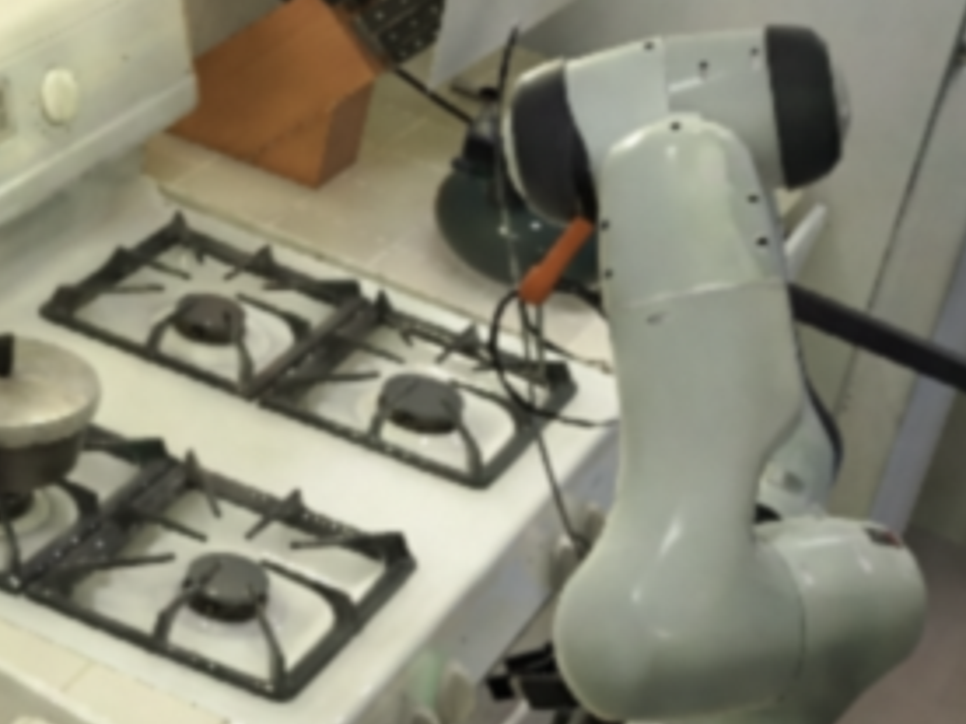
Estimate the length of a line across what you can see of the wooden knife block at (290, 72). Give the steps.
Real size ≈ 17.4 cm
Opposite edges: (221, 45), (370, 103)
Apparent size = √((370 - 221)² + (103 - 45)²) = 160 px
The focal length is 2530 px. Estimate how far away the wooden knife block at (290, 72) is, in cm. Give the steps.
Depth = focal length · real size / apparent size = 2530 · 17.4 / 160 = 275.1 cm
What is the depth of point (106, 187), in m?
2.514
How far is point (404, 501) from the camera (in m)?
2.216
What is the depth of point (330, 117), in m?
2.615
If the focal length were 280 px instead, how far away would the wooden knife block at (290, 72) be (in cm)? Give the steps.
Depth = focal length · real size / apparent size = 280 · 17.4 / 160 = 30.4 cm
